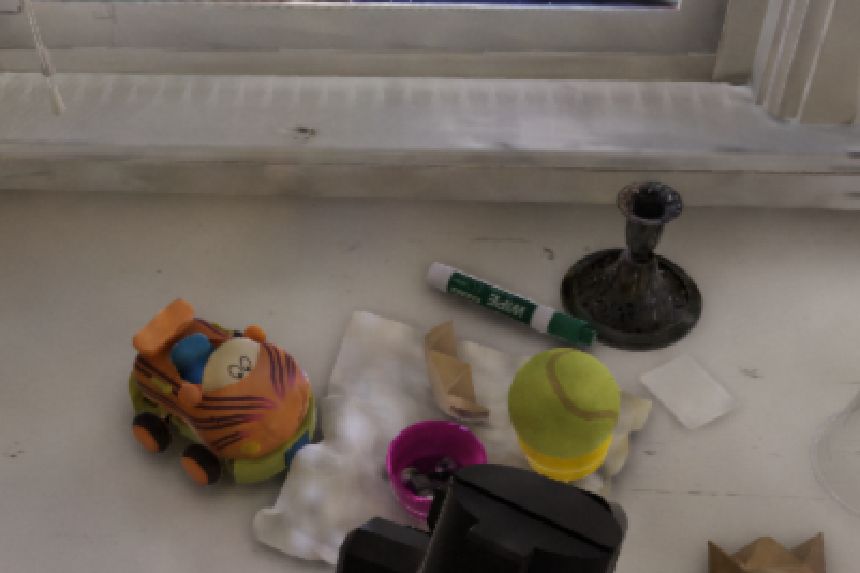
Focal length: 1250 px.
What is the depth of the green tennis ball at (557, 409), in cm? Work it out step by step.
True size ≈ 6.1 cm
Edge pixels: (525, 442), (602, 365)
Apparent size = sqrt((602 - 525)^2 + (442 - 365)^2) = 109 px
Depth = focal length * true size / apparent size = 1250 * 6.1 / 109 = 70.0 cm
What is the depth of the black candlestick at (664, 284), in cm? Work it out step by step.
True size ≈ 7.6 cm
Edge pixels: (610, 249), (701, 309)
Apparent size = sqrt((701 - 610)^2 + (309 - 249)^2) = 109 px
Depth = focal length * true size / apparent size = 1250 * 7.6 / 109 = 87.2 cm
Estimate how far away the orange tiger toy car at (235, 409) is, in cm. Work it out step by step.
True size ≈ 12.3 cm
Edge pixels: (131, 341), (298, 450)
Apparent size = sqrt((298 - 131)^2 + (450 - 341)^2) = 199 px
Depth = focal length * true size / apparent size = 1250 * 12.3 / 199 = 77.3 cm
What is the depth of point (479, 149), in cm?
86.5
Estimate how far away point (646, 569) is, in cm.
71.6
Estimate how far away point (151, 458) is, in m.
0.79
